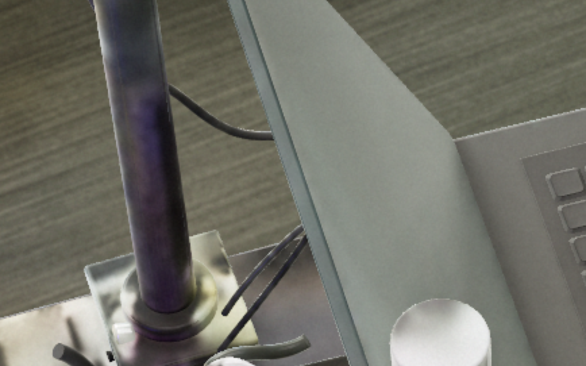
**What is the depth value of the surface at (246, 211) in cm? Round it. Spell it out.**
two hundred ninety-three centimetres

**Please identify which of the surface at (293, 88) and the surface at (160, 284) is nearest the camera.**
the surface at (293, 88)

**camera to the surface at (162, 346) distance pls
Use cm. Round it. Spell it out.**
one hundred ninety-two centimetres

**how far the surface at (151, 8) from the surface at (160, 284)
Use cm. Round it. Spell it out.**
twenty-one centimetres

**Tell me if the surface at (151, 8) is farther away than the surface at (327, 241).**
yes

